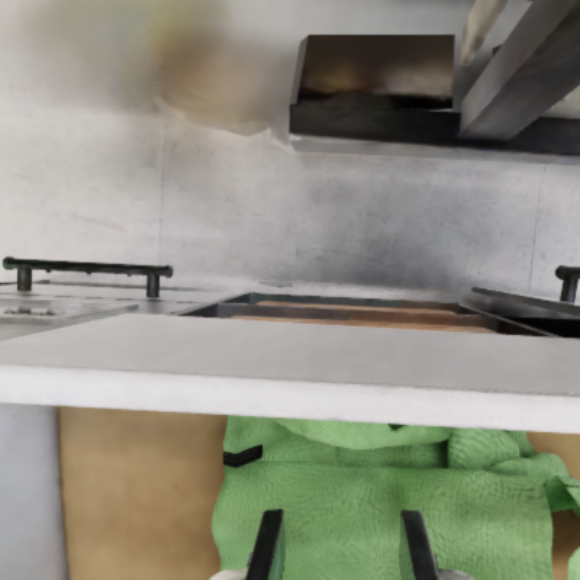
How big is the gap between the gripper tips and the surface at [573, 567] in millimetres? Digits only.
91
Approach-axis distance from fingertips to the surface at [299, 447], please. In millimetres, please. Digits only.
66
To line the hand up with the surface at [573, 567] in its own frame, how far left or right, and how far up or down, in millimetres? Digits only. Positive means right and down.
89, 18
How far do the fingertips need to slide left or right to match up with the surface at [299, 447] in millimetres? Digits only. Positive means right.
-23
